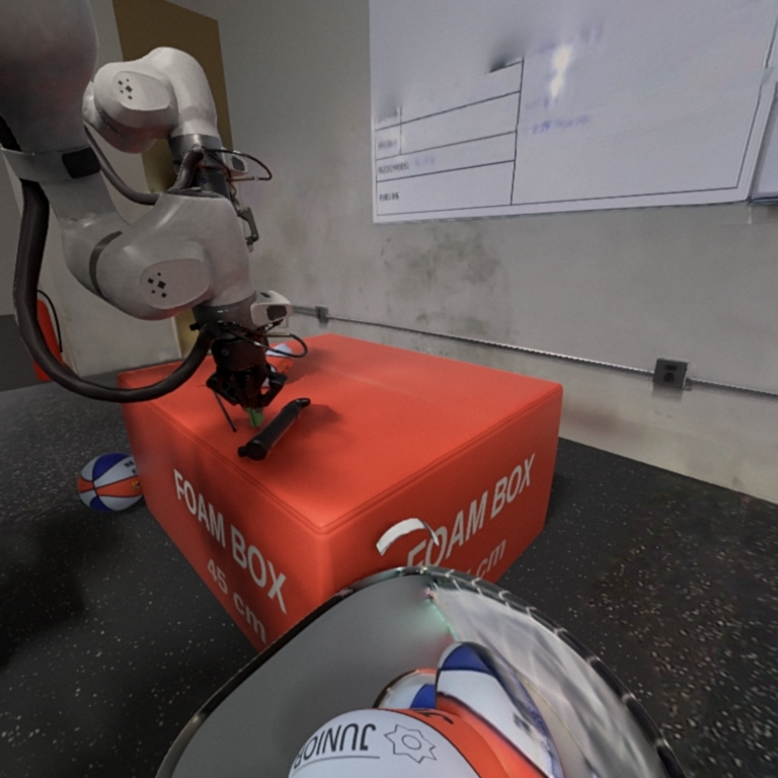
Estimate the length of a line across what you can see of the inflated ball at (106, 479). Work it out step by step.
Actual size ~ 16.8 cm
Edges: (100, 456), (116, 511)
Apparent size = sqrt((116 - 100)**2 + (511 - 456)**2) = 57 px
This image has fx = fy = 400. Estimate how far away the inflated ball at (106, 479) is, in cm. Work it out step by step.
Distance from the camera = focal length * actual size / apparent size = 400 * 16.8 / 57 = 117.9 cm
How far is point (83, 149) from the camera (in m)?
0.435
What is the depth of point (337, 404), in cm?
85.6
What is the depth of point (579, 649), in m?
0.380
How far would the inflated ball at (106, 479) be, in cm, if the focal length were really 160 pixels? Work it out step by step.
Distance from the camera = focal length * actual size / apparent size = 160 * 16.8 / 57 = 47.2 cm
